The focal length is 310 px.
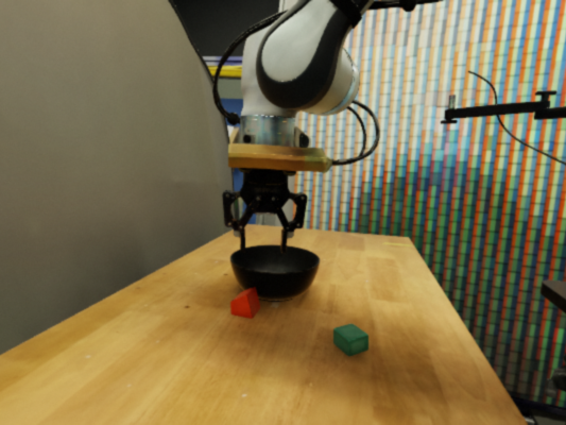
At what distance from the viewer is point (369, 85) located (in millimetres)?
1213

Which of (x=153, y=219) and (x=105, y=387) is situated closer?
(x=105, y=387)

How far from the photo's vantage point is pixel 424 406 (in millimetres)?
330

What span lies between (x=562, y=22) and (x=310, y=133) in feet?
2.864

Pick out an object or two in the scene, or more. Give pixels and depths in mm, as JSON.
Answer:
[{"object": "green block", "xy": [346, 334], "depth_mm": 418}, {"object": "red block", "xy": [245, 302], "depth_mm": 492}, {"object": "black bowl", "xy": [258, 266], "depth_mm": 664}]

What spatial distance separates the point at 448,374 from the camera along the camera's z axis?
1.253 ft

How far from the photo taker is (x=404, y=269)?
2.464ft

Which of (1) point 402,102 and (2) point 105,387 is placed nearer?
(2) point 105,387

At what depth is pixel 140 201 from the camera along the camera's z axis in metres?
0.697

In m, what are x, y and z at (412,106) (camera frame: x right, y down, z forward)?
(0.482, -0.394, 1.171)

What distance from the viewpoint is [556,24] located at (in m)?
1.023

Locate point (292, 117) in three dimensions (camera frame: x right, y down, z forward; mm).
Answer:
(14, -146, 478)

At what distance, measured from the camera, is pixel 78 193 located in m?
0.540

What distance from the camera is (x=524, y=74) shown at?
1.060m

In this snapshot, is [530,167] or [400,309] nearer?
[400,309]

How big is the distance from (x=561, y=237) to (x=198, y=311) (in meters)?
1.207

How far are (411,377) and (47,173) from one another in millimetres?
605

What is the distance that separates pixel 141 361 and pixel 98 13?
0.672 metres
